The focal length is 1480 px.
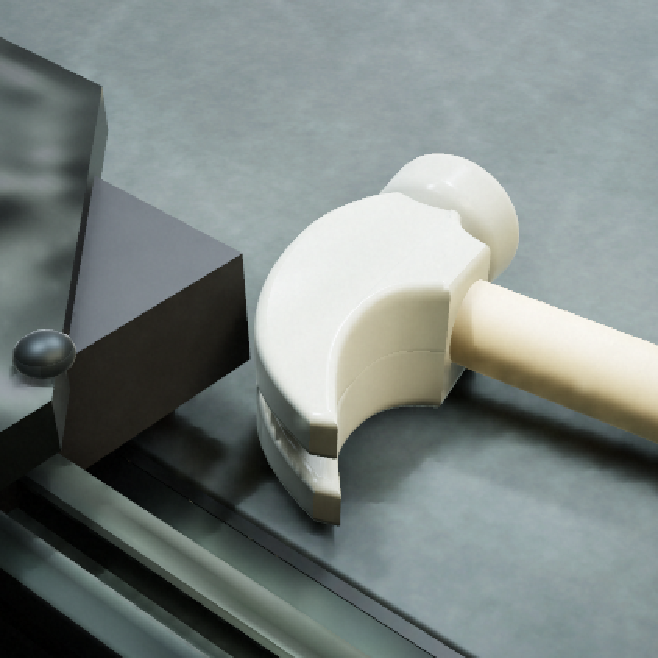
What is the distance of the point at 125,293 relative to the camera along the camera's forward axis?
22.1 cm

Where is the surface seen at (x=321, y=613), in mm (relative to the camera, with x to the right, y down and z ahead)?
(-1, 41, 215)

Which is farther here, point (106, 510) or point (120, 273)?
point (120, 273)

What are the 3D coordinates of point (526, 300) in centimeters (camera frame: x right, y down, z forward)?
(3.2, -0.5, 23.8)

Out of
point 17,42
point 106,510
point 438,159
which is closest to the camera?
point 106,510

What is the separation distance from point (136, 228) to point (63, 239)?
1.4 cm

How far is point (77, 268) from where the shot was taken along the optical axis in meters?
0.224

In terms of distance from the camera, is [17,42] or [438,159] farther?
[17,42]

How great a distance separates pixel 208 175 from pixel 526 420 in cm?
9.8

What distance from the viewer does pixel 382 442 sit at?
24.2 cm

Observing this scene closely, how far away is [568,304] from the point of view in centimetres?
27.0

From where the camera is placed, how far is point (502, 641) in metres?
0.208

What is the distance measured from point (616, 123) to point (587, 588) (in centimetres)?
13.8

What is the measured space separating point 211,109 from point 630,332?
11.6 centimetres

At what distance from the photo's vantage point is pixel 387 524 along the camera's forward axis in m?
0.227

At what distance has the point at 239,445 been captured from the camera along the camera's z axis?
0.242 metres

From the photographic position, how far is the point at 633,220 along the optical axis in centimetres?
29.2
